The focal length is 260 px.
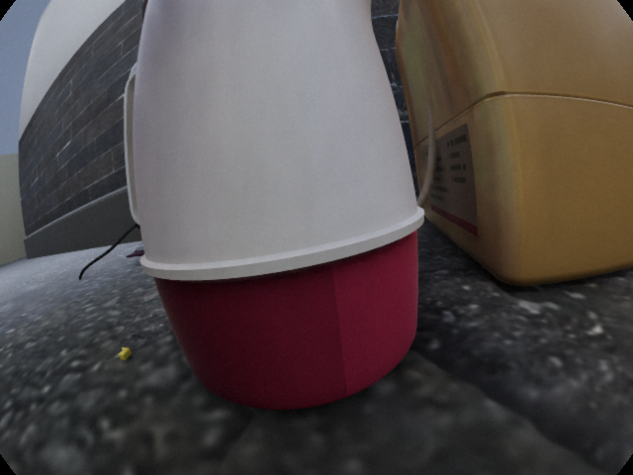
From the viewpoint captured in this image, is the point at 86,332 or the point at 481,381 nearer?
the point at 481,381

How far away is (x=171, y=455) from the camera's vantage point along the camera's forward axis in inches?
2.47

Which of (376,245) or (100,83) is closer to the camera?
(376,245)

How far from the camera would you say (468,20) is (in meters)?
0.11

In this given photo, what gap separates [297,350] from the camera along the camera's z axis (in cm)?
8.0

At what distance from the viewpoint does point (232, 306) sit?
77 millimetres

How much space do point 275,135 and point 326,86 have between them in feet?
0.08

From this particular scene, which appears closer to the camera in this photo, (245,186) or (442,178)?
(245,186)

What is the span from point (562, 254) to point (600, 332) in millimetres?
60

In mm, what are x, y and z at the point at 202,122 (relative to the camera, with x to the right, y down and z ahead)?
(-33, -34, 67)

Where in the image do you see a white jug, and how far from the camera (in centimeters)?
(290, 111), 6.9 centimeters

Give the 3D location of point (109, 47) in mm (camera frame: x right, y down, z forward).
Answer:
(-1074, -982, 811)

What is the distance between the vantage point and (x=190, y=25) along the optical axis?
63mm

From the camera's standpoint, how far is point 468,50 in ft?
0.39

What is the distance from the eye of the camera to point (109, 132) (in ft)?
2.91

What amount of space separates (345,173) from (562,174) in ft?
0.47

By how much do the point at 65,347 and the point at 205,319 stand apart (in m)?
0.18

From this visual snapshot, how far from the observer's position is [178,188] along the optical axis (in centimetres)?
7.2

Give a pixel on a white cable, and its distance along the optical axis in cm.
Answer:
(427, 181), 26.0 cm
